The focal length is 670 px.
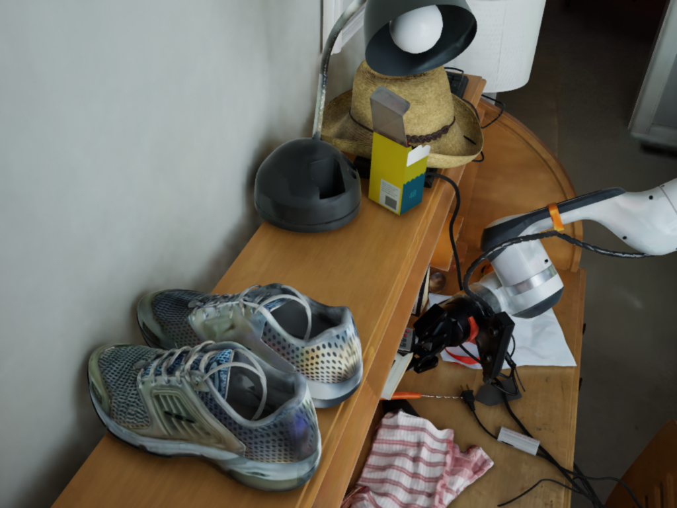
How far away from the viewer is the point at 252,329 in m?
0.698

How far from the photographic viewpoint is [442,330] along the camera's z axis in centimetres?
117.8

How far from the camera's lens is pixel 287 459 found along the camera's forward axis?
0.627m

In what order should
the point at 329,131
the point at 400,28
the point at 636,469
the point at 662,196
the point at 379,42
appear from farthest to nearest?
the point at 636,469 > the point at 329,131 > the point at 662,196 > the point at 379,42 > the point at 400,28

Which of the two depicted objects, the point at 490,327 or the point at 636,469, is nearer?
the point at 490,327

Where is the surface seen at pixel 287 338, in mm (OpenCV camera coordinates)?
(-52, 86, 689)

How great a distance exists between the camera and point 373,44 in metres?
0.766

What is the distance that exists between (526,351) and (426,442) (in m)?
0.339

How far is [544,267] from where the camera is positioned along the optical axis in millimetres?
1181

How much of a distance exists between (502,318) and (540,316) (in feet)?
1.166

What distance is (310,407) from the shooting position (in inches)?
24.72

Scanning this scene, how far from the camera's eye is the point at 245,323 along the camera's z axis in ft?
2.297

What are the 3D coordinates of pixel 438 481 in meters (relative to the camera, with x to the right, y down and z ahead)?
(0.167, 0.379, 1.126)

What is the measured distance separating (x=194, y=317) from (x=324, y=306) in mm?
144

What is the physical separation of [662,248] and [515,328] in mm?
403

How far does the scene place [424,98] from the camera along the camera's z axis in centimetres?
109.9

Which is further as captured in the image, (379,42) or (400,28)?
(379,42)
